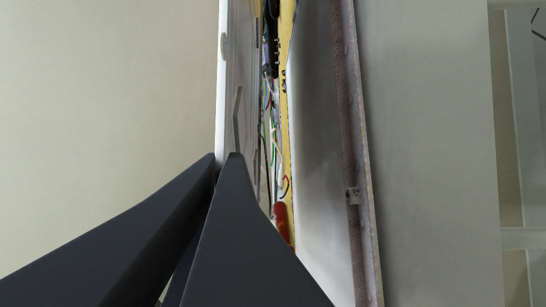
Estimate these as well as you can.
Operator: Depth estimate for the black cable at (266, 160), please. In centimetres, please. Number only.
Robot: 64.2
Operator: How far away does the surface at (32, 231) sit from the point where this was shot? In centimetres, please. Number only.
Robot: 80.4
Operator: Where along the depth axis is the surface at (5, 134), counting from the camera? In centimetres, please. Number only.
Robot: 81.7
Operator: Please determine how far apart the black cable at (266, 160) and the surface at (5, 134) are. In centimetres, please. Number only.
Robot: 67.5
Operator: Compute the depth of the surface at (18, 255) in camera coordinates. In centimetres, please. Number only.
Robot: 79.9
